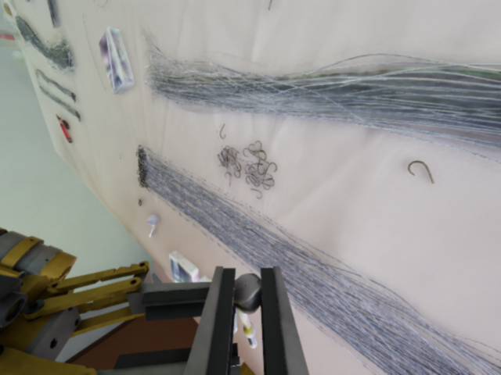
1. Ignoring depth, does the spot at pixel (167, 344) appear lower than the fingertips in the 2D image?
yes
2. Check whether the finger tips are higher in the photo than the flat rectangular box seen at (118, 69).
no
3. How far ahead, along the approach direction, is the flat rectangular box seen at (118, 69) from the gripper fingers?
roughly 25.4cm
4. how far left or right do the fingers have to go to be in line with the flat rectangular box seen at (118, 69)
left: 19.0cm
